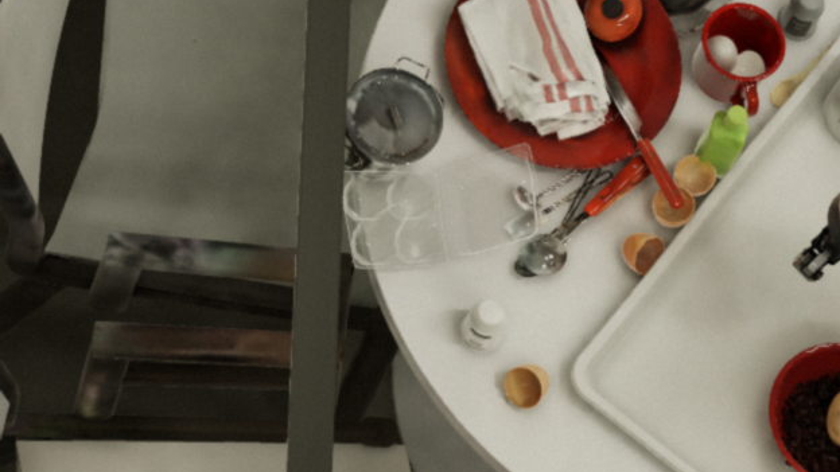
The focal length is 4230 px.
Measure the clear plastic egg carton at x=486, y=195 for me, longest side. No need to be exact. Use a full sentence.
Answer: The physical length of the clear plastic egg carton at x=486, y=195 comes to roughly 0.2 m.
